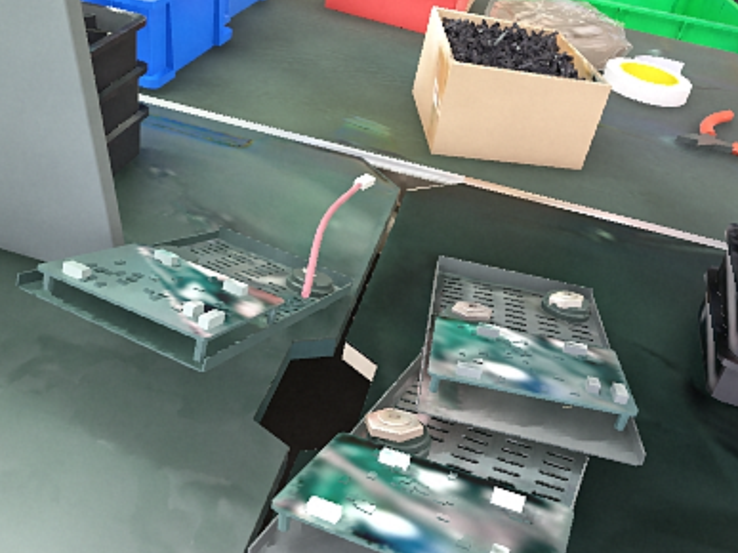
What distance separates the point at column 697, row 475 from the camera? Roughly is fine.

38cm

how far away is the green circuit board at column 580, row 376 from the camera in this shot
Roughly is fine.

35cm

What's the depth of the point at column 164, row 346 in this frame? Roughly is fine.

31cm

Of the point at column 645, row 532 and the point at column 222, row 163, which one is farther from the camera?

the point at column 222, row 163

In this picture, how far from the camera is the point at column 86, row 527? Roughly is fine.

30cm

